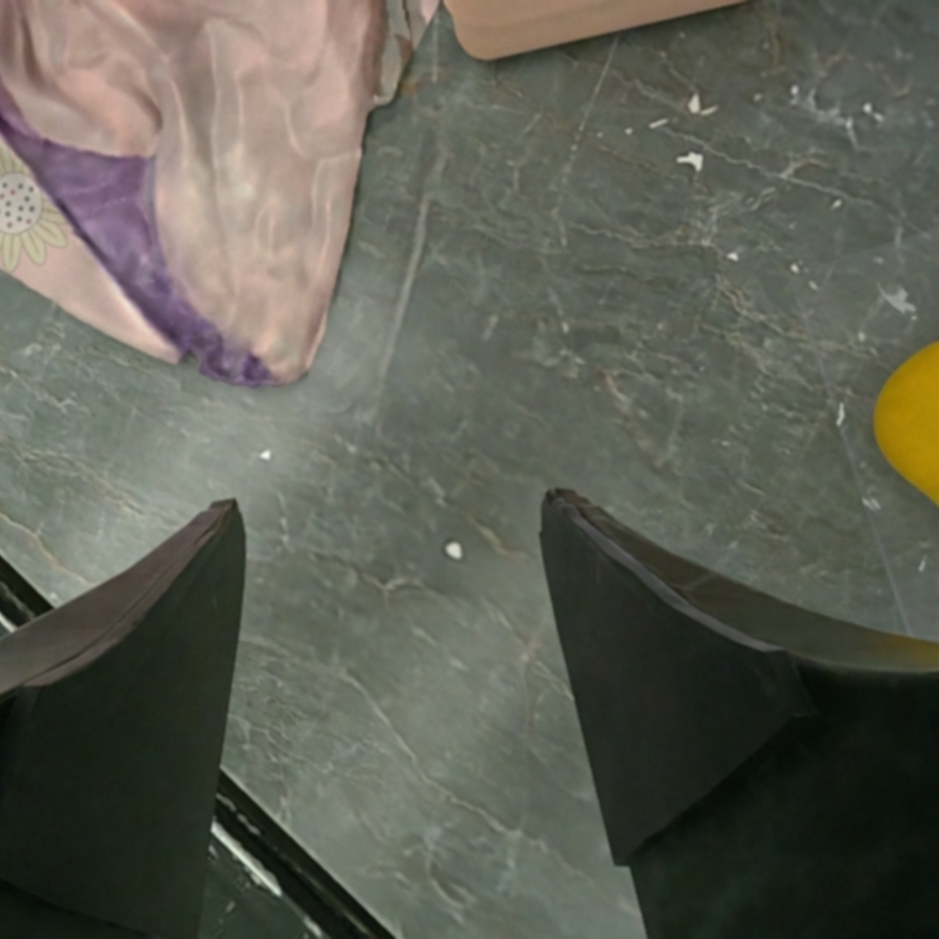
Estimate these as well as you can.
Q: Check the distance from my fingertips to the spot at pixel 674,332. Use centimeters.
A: Straight-line range from the fingertips to the spot at pixel 674,332: 24.3 centimeters.
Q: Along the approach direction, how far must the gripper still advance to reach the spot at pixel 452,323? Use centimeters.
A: Moving straight along its axis, the tool tip reaches the level of the spot at pixel 452,323 after 18.0 centimeters.
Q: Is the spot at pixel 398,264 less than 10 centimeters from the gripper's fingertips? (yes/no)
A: No
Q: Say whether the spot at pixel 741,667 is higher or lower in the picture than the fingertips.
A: In the picture, the spot at pixel 741,667 appears lower than the fingertips.
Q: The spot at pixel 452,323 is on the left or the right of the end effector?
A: For alignment with the spot at pixel 452,323, the direction of travel is right.
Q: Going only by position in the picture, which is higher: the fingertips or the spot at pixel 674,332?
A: The spot at pixel 674,332 is higher in the picture.
